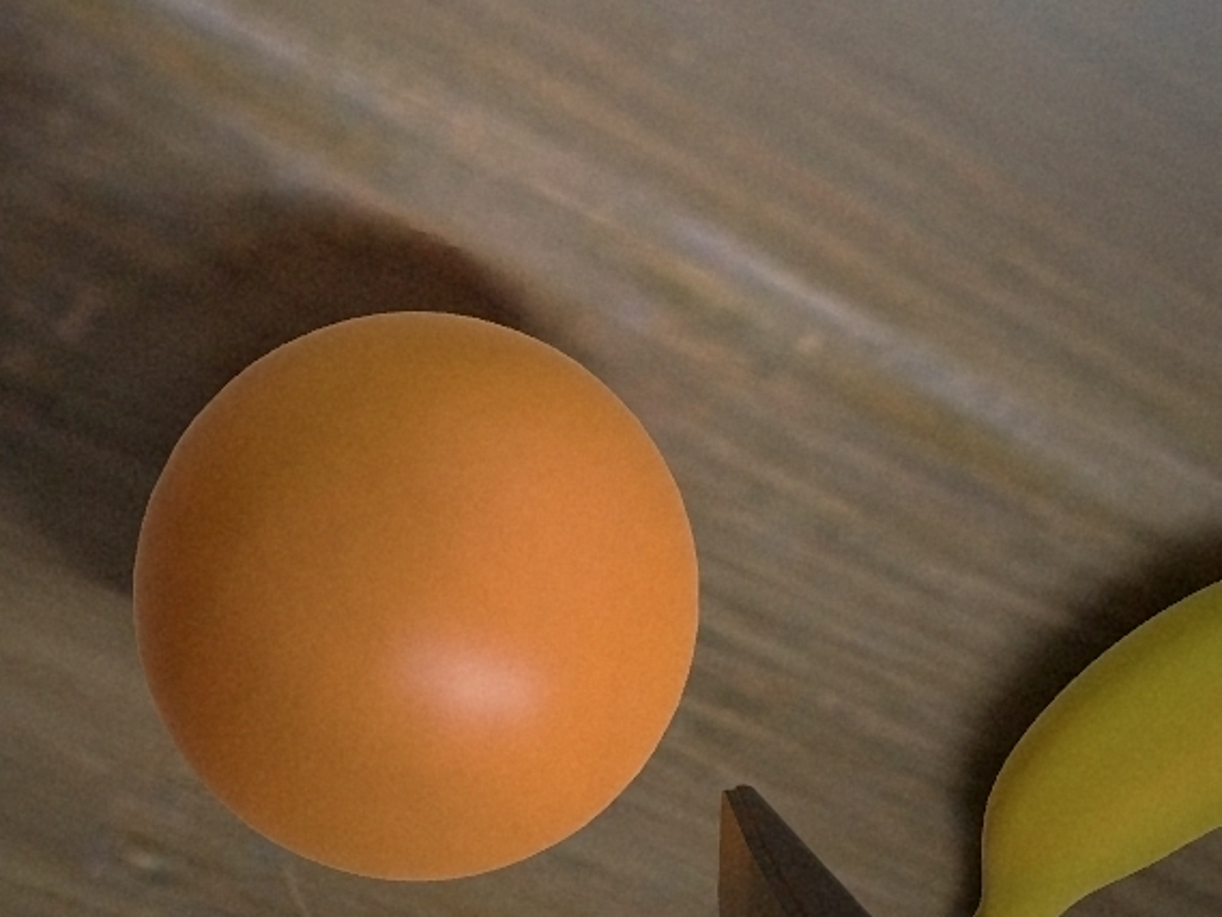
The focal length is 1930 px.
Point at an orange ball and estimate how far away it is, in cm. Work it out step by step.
Pixel: (464, 671)
Edge pixels: (415, 311), (415, 880)
Size in pixels = 880 - 311 = 569 px
True size ≈ 7.2 cm
Distance = focal length · true size / size in pixels = 1930 · 7.2 / 569 = 24.4 cm
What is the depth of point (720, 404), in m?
0.293
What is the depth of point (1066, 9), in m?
0.264
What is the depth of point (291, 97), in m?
0.269
